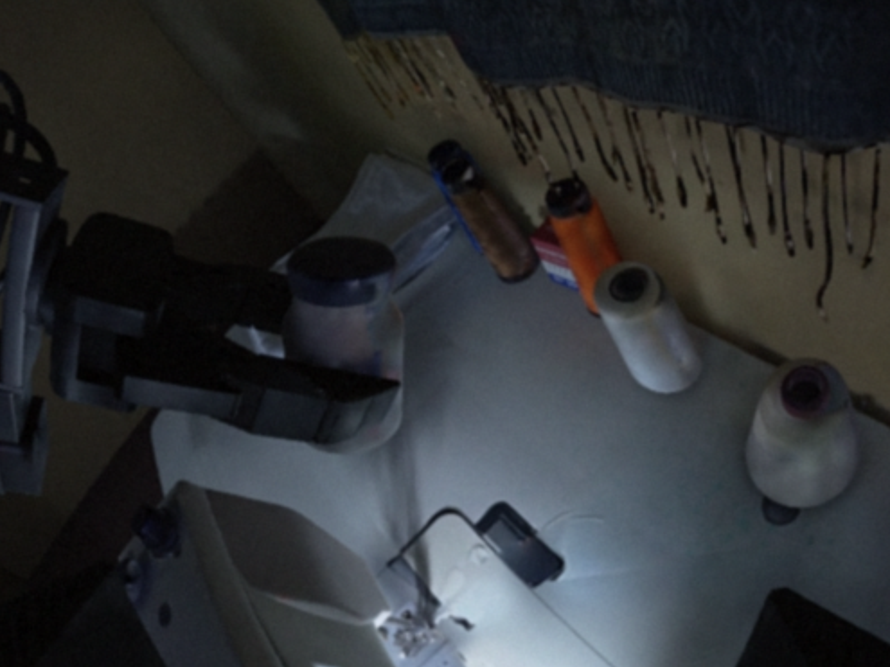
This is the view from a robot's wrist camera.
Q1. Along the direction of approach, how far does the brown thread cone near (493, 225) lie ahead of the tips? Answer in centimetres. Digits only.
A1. 40.3

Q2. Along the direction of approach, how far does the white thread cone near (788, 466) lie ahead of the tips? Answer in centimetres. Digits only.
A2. 16.7

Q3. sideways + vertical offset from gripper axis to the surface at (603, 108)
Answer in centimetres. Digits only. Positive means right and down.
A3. 6.2, -9.7

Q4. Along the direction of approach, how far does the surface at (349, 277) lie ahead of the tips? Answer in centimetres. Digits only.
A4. 15.4

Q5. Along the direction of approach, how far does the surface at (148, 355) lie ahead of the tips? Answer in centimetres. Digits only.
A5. 10.1

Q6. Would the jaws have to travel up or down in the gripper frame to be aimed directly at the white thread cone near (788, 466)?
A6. down

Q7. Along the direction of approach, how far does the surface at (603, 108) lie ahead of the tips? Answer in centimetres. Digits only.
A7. 20.7

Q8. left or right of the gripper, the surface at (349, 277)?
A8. left

